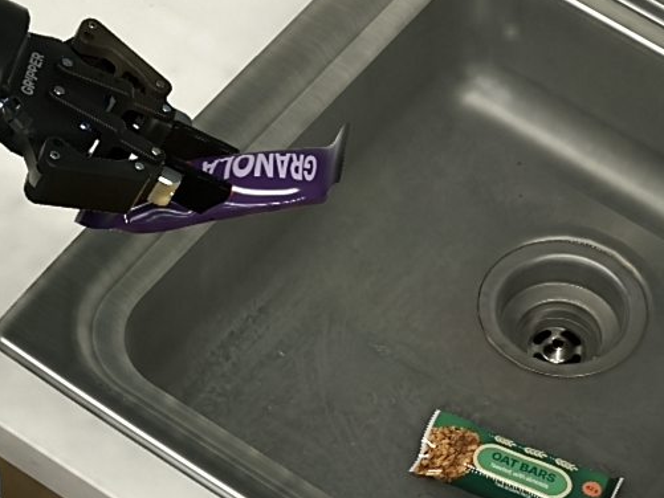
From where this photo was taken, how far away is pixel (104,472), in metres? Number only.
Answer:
2.07
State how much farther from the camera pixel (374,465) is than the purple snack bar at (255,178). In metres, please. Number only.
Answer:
0.47
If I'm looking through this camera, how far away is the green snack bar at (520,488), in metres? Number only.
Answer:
2.19
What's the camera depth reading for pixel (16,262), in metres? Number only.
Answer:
2.16
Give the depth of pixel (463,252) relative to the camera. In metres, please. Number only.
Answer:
2.34
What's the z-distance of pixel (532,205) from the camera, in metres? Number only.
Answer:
2.36
